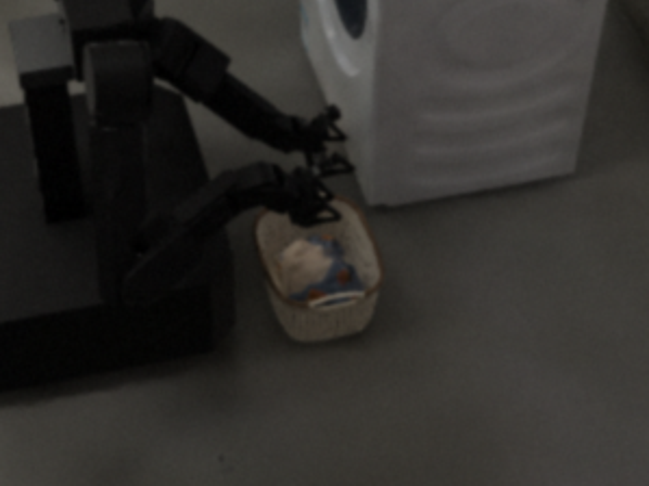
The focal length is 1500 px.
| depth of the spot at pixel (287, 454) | 2.89 meters. |
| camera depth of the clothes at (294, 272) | 3.08 meters. |
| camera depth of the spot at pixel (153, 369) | 3.02 meters. |
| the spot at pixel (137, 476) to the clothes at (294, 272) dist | 0.54 meters. |
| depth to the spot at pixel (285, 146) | 3.23 meters. |
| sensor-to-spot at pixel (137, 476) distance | 2.84 meters. |
